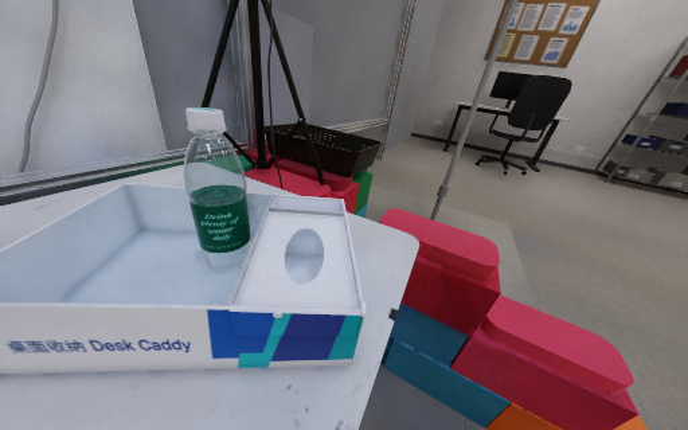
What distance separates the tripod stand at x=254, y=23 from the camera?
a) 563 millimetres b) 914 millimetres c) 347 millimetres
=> a
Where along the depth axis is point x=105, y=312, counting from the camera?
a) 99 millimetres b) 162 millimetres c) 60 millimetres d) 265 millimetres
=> b
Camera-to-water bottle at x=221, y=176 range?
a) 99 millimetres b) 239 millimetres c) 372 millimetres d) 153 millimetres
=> b
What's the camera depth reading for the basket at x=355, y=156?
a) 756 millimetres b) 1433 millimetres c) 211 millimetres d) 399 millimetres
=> a
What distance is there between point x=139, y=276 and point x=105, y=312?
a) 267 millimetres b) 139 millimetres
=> b
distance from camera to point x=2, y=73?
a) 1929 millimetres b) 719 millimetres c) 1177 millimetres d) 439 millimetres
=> d
